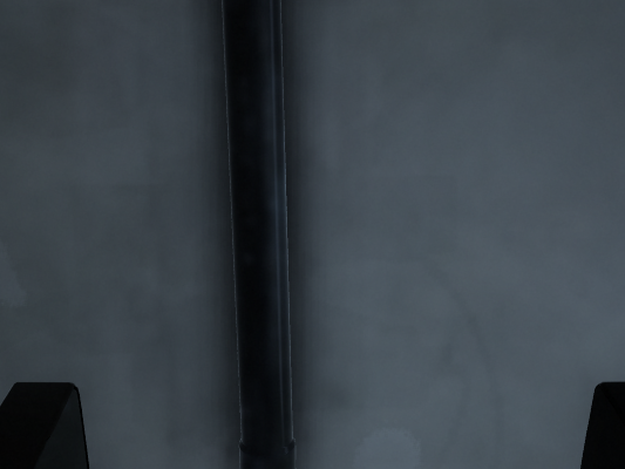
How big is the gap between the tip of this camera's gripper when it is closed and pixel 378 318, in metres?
0.06

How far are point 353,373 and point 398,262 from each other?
0.080 ft

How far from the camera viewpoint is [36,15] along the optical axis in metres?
0.14

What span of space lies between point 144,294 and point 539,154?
0.08 meters

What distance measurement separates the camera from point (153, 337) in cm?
15.2

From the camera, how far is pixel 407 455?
0.16m

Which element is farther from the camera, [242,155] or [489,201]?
[489,201]

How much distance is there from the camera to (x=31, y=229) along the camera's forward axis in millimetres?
145

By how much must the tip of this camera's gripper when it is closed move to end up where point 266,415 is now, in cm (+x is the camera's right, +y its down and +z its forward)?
(-1.1, 0.9, 4.2)

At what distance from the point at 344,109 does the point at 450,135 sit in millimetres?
21

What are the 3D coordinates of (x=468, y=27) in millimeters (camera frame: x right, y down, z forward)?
(28, -38, 144)

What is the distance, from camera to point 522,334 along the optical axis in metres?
0.16

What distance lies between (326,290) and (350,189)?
0.067 feet

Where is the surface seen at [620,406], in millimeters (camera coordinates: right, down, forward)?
(33, 18, 85)

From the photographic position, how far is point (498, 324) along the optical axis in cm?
15.7

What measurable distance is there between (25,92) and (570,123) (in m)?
0.10

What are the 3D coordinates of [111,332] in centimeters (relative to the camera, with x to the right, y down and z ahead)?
(-3.9, 1.9, 15.1)

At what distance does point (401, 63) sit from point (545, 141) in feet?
0.10

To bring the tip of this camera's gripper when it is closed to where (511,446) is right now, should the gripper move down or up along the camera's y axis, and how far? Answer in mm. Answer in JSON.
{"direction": "down", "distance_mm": 20}

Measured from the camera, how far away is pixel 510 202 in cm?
15.2

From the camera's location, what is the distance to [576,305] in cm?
15.8

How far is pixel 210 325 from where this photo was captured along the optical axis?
6.01 inches

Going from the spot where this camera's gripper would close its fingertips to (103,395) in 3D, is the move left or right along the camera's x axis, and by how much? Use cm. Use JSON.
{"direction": "left", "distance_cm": 4.4}
